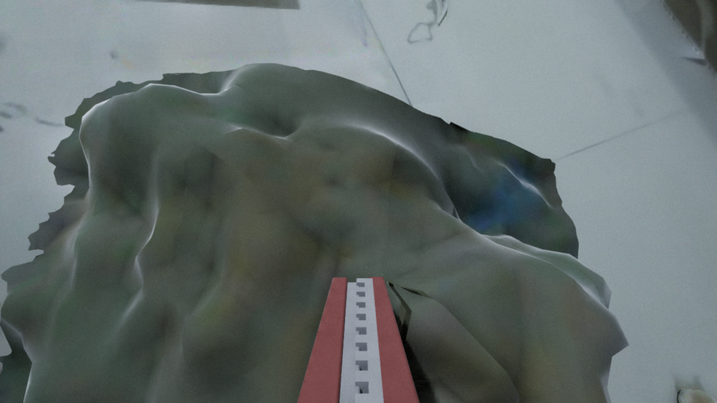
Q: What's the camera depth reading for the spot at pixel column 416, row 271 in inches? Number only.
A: 3.0
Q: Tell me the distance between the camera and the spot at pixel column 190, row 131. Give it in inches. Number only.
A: 3.7
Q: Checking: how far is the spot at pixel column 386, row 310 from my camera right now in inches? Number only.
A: 2.4
